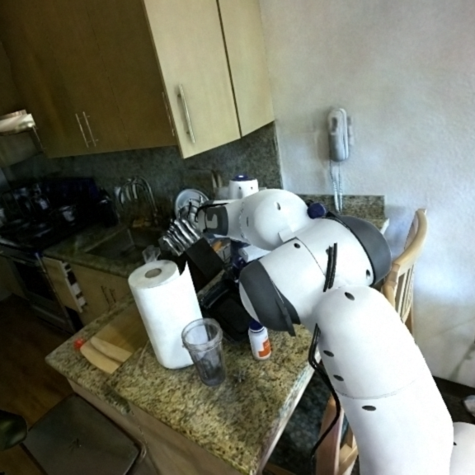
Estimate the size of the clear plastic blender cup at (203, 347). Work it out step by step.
True span ≈ 17.4 cm
Edge pixels: (200, 318), (207, 385)
Span in the image = √((207 − 200)² + (385 − 318)²) = 67 px
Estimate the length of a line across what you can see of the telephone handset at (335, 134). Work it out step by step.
True span ≈ 21.1 cm
Edge pixels: (334, 110), (337, 162)
Span in the image = √((337 − 334)² + (162 − 110)²) = 52 px
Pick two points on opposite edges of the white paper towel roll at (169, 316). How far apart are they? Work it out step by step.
True span ≈ 31.1 cm
Edge pixels: (154, 261), (184, 366)
Span in the image = √((184 − 154)² + (366 − 261)²) = 109 px
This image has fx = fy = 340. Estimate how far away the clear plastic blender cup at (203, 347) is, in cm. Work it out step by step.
Distance = focal length × true span / span in the image = 340 × 17.4 / 67 = 88.3 cm
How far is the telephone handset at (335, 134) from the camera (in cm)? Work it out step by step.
Distance = focal length × true span / span in the image = 340 × 21.1 / 52 = 138.0 cm
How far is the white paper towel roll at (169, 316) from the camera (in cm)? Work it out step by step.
Distance = focal length × true span / span in the image = 340 × 31.1 / 109 = 97.0 cm
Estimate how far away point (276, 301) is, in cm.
43.7
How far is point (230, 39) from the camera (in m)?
1.248
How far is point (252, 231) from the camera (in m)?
0.537
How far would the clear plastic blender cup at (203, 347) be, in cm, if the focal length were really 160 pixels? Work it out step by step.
Distance = focal length × true span / span in the image = 160 × 17.4 / 67 = 41.6 cm
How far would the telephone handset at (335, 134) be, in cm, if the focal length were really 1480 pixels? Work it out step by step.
Distance = focal length × true span / span in the image = 1480 × 21.1 / 52 = 600.5 cm
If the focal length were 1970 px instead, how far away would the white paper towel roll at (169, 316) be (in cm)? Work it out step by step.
Distance = focal length × true span / span in the image = 1970 × 31.1 / 109 = 562.1 cm
